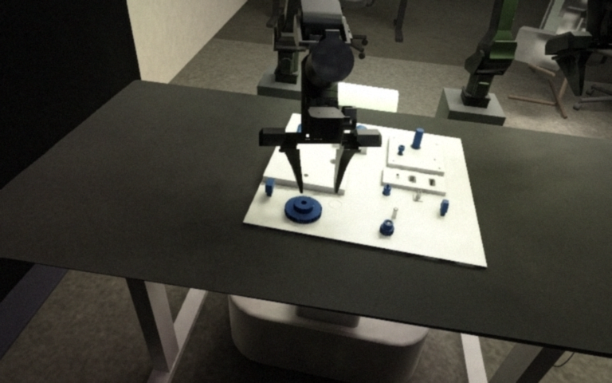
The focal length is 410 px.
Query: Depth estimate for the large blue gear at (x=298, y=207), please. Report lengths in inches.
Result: roughly 26.3 inches
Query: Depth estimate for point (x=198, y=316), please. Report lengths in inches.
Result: roughly 59.6 inches
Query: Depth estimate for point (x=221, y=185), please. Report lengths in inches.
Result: roughly 29.2 inches
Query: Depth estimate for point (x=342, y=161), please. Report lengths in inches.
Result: roughly 25.1 inches
